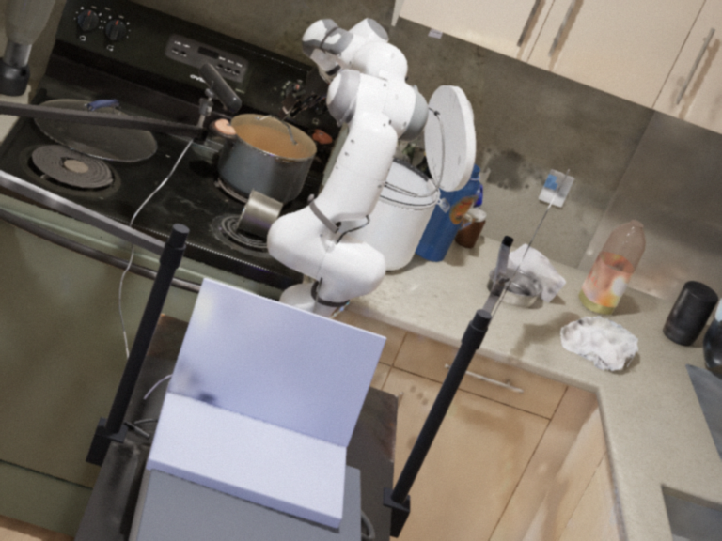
[INFO] the plastic bottle at pixel column 611, row 271 observed depth: 3.79 meters
[INFO] d(the plastic bottle at pixel column 611, row 271, the grey pot at pixel column 274, row 172): 0.94 meters
[INFO] the spot at pixel column 335, row 69 ↔ the white cloth at pixel column 579, row 338 distance: 0.95 meters
